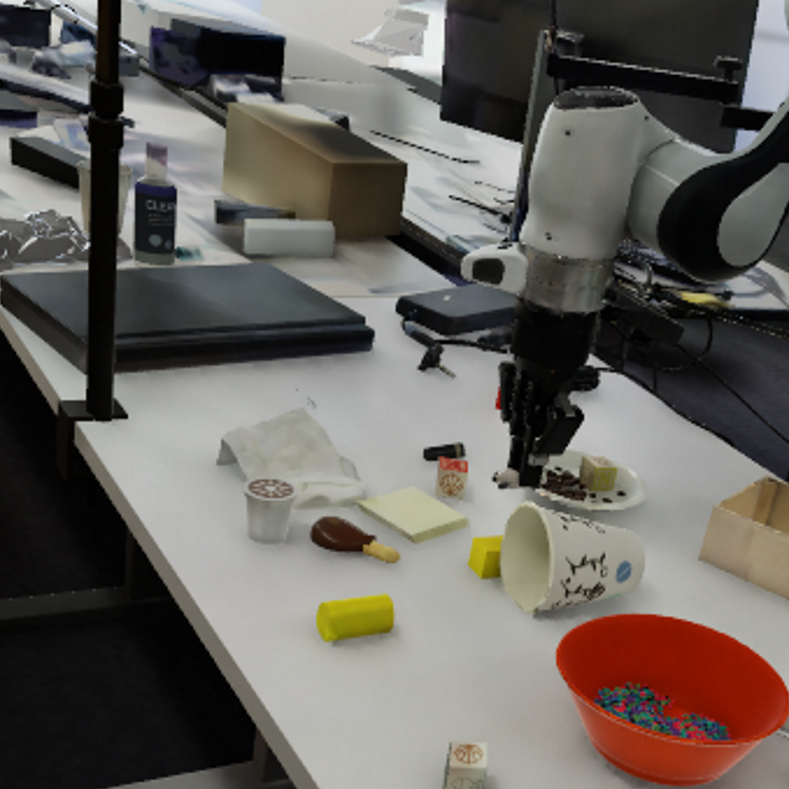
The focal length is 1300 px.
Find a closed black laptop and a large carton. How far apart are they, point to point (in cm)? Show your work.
Closed black laptop: pixel (157, 331), depth ≈ 150.1 cm
Large carton: pixel (364, 196), depth ≈ 214.7 cm
Gap across the image ≈ 38.3 cm
Depth gap = 214.7 - 150.1 = 64.6 cm
Straight-line distance = √(gap across the image² + depth gap²) = √(38.3² + 64.6²) = 75.1 cm
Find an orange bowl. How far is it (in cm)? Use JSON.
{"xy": [608, 643], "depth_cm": 103.0}
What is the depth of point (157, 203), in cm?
177.4
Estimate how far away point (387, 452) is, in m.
1.407
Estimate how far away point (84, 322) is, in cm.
148.7
